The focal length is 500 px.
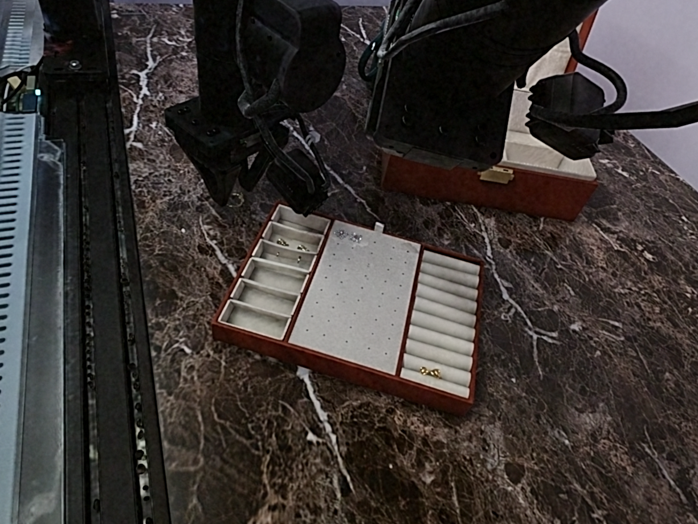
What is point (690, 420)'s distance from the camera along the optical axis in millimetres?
431

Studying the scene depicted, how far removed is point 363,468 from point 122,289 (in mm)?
255

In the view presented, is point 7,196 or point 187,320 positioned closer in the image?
point 187,320

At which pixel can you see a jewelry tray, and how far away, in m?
(382,289), 0.439 m

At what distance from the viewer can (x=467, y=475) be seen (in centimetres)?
36.7

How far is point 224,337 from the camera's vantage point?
39.9cm

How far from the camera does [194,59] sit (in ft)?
2.27

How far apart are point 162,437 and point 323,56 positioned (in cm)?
28.6

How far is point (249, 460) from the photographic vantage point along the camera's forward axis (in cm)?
34.8

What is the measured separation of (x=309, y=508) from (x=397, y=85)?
273 millimetres

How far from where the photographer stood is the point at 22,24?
671 millimetres

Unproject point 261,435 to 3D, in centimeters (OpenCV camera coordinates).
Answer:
(-6.4, 12.6, 36.1)

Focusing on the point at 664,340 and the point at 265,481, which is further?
the point at 664,340

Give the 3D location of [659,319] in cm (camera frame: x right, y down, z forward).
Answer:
(31.3, 5.8, 50.4)

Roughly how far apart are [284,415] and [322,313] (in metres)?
0.09

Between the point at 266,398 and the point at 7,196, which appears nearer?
the point at 266,398

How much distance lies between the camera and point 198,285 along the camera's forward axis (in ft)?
1.44

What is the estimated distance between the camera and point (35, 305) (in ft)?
1.30
